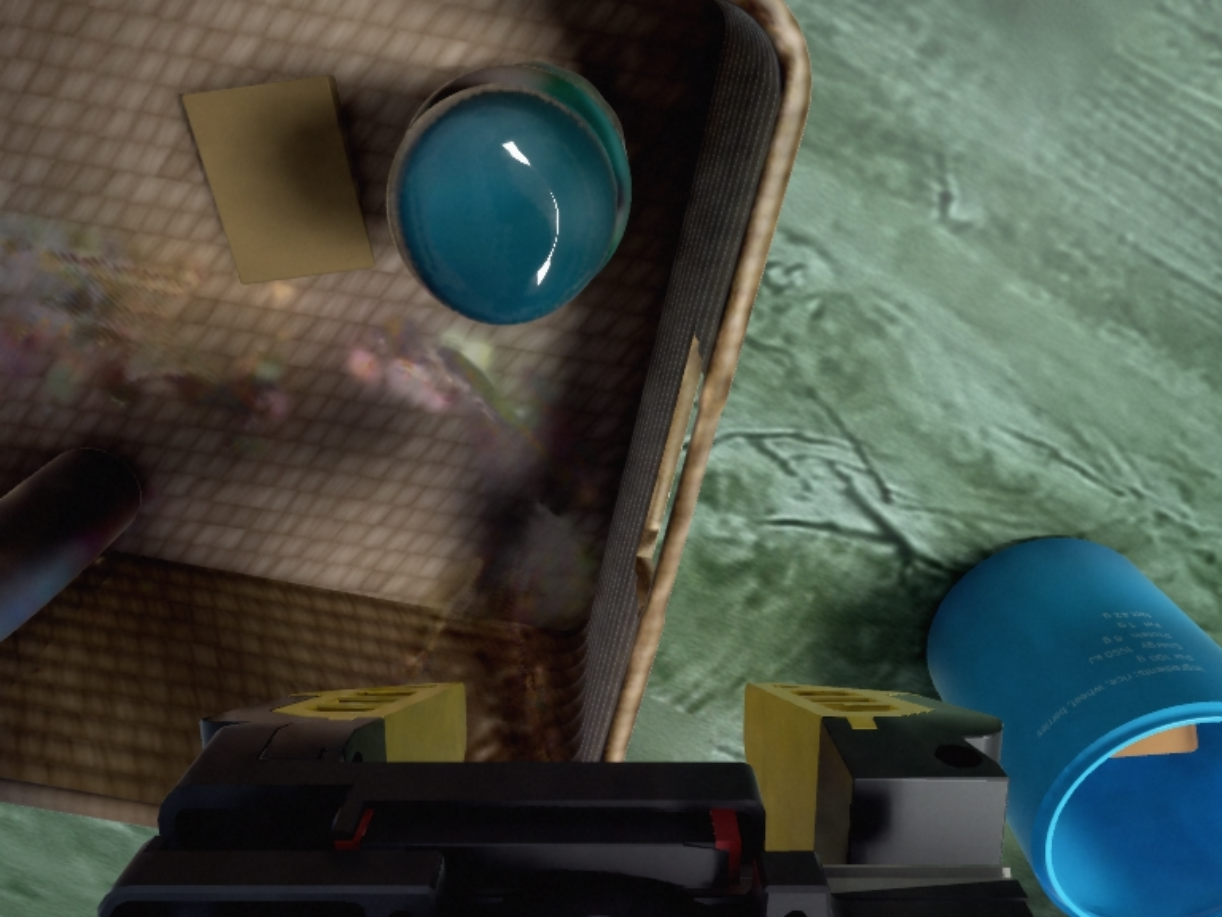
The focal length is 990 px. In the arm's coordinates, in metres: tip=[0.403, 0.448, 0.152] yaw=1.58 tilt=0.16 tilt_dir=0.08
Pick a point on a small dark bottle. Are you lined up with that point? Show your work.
Small dark bottle: at (94, 489)
Spot straight below the gripper: (601, 414)
Gap right in the image ≈ -0.180 m
Gap up in the image ≈ -0.018 m
Image right, in the arm's axes = (cos(yaw), sin(yaw)) = (cos(1.58), sin(1.58)) = (-0.009, 1.000)
Image up, in the arm's axes = (-sin(yaw), cos(yaw)) = (-1.000, -0.009)
Move = gap right × image right + gap up × image up = -0.180 × (-0.009, 1.000) + (-0.018) × (-1.000, -0.009) = (0.020, -0.180) m
Target = tip + move = (0.403, 0.448) + (0.020, -0.180) = (0.423, 0.268) m
Length of the move = √(0.020² + (-0.180)²) = 0.181 m
Lined up (within 0.02 m)? 0.181 ≥ 0.02, so no
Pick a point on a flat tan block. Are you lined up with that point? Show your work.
Flat tan block: at (272, 180)
Spot straight below the gripper: (601, 414)
Gap right in the image ≈ -0.110 m
Gap up in the image ≈ 0.086 m
Image right, in the arm's axes = (cos(yaw), sin(yaw)) = (cos(1.58), sin(1.58)) = (-0.009, 1.000)
Image up, in the arm's axes = (-sin(yaw), cos(yaw)) = (-1.000, -0.009)
Move = gap right × image right + gap up × image up = -0.110 × (-0.009, 1.000) + 0.086 × (-1.000, -0.009) = (-0.085, -0.111) m
Target = tip + move = (0.403, 0.448) + (-0.085, -0.111) = (0.318, 0.337) m
Length of the move = √((-0.085)² + (-0.111)²) = 0.140 m
Lined up (within 0.02 m)? 0.140 ≥ 0.02, so no
